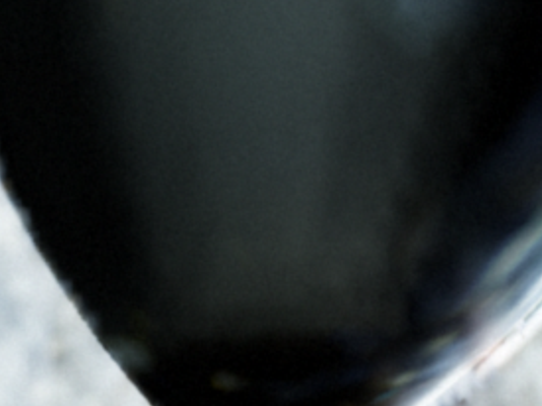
How far apart are the surface at (223, 8) and the surface at (456, 239) in real space, point to point?
34.2 centimetres.
how far is the surface at (166, 284) from the surface at (503, 341) in real life
76.2 centimetres.
Camera distance of the surface at (166, 284)?
36.7 centimetres.
Given 33 centimetres, is the surface at (223, 8) nearer the camera than that? Write 1 for yes and 0 for no.
1
Is the surface at (286, 119) more than 49 centimetres from where the picture was taken? Write 1 for yes and 0 for no.
0
Which is closer to the camera if you compare the surface at (503, 341) and the surface at (456, 239)?
The surface at (456, 239).
